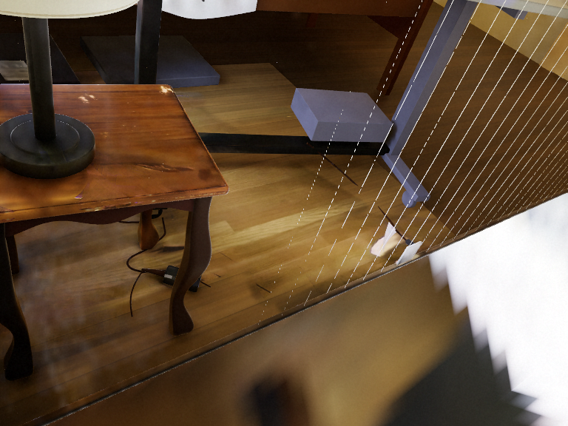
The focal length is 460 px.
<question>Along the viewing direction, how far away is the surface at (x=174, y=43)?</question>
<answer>about 7.3 feet</answer>
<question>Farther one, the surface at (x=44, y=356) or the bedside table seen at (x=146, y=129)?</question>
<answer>the surface at (x=44, y=356)</answer>
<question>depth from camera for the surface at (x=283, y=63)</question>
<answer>about 8.2 feet</answer>
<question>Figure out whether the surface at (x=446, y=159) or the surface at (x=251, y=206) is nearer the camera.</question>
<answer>the surface at (x=251, y=206)</answer>
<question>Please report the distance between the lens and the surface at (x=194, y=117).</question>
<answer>about 6.2 feet</answer>
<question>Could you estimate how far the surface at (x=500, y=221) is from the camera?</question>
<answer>about 6.3 feet</answer>
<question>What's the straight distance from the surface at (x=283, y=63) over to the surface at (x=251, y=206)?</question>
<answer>about 4.0 feet</answer>
